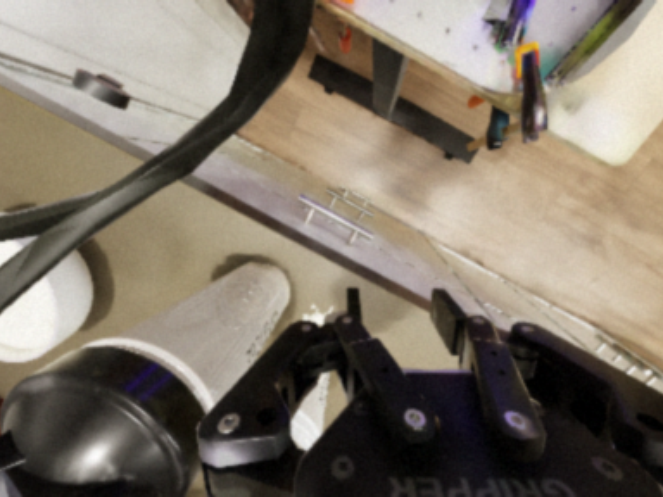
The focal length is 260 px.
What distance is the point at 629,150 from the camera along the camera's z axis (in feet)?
1.057

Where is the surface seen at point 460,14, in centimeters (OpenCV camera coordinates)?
(16.2, -28.9, 30.8)

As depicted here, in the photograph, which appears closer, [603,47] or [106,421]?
[106,421]

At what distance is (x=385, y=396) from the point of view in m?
0.070

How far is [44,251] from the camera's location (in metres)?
0.054

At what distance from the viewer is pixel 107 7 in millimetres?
539

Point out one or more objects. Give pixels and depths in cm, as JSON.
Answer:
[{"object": "white bowl", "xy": [75, 297], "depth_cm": 29.6}, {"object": "clear shaker", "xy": [220, 311], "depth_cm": 19.2}]

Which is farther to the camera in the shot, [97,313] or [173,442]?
[97,313]

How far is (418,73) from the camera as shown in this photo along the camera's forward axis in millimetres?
1009

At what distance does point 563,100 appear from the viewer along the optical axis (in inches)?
12.62

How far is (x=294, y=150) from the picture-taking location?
1173 millimetres

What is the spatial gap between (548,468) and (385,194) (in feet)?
3.792

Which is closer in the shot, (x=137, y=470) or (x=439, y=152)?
(x=137, y=470)

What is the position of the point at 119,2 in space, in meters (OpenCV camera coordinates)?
(-0.418, -0.496, 0.551)

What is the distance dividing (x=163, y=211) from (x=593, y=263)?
5.152 feet

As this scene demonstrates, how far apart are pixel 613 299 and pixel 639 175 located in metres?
0.551

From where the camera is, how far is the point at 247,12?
2.831 feet

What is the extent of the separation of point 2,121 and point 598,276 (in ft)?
5.822
